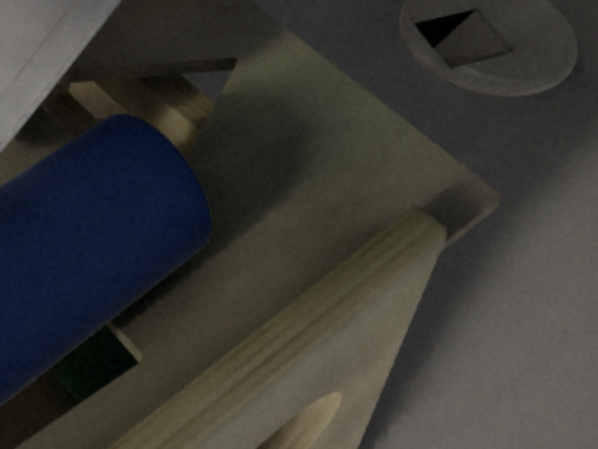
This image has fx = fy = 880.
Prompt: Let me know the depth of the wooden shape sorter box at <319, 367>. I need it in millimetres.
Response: Approximately 151 millimeters.

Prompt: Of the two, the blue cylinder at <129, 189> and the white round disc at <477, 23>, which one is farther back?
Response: The white round disc.

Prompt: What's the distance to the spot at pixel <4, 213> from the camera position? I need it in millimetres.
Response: Approximately 130 millimeters.

